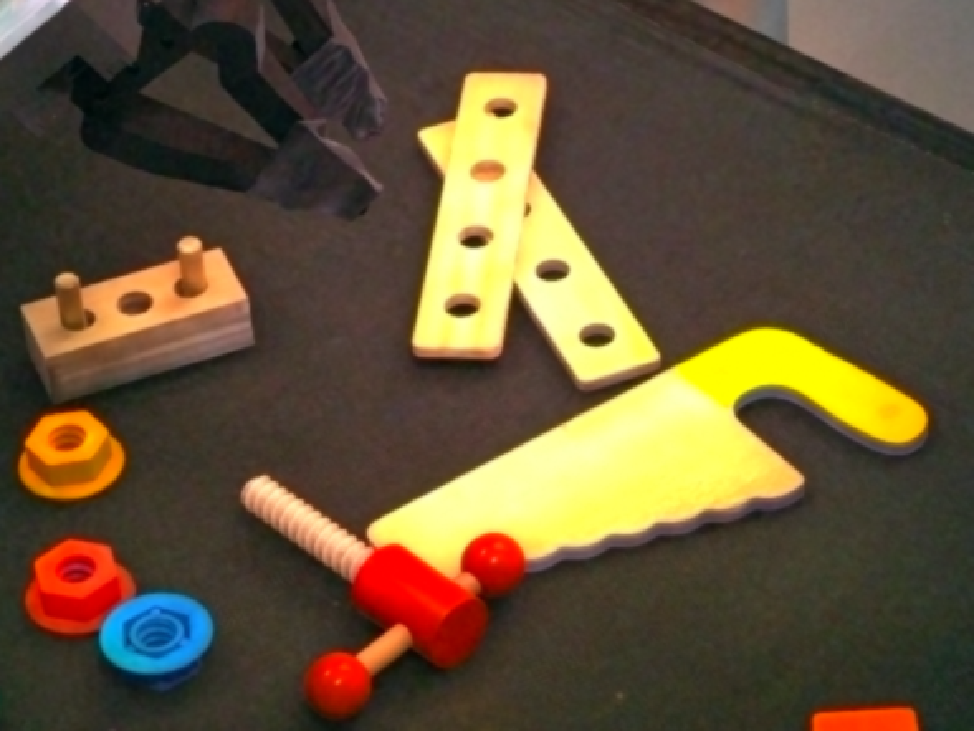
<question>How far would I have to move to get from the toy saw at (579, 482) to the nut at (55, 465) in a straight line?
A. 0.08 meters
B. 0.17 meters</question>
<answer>B</answer>
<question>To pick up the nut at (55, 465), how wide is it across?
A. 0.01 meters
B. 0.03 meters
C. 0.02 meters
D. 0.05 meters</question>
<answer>B</answer>
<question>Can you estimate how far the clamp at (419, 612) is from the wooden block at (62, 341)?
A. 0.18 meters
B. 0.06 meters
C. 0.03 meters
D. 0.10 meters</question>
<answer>A</answer>
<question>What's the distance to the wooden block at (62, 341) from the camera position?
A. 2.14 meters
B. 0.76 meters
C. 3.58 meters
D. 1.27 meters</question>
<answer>D</answer>
